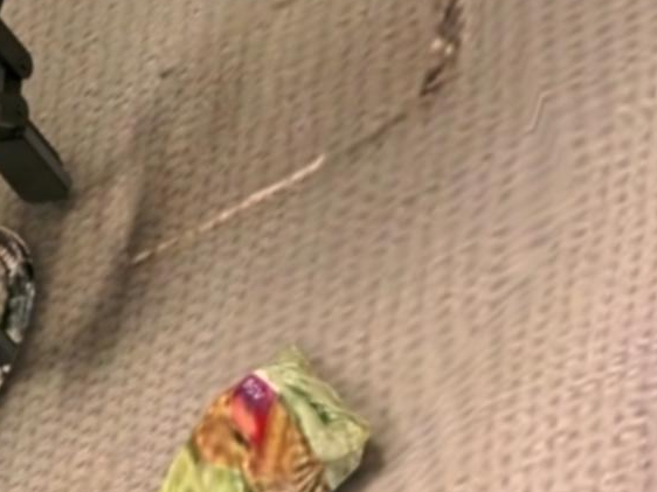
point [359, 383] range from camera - 1.90 m
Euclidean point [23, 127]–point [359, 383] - 0.23 m
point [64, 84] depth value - 2.15 m
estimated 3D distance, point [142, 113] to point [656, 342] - 0.36 m
